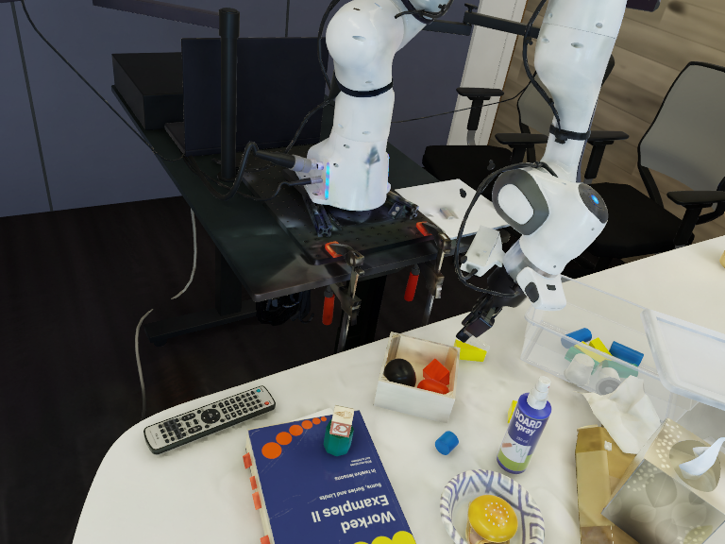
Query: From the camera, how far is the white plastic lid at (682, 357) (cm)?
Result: 105.1 cm
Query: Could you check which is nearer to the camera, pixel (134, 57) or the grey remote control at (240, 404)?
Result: The grey remote control at (240, 404)
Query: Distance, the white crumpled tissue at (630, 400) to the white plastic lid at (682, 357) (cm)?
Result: 12.2 cm
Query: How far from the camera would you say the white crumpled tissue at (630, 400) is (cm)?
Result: 104.1 cm
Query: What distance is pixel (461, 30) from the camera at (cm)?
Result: 149.3 cm
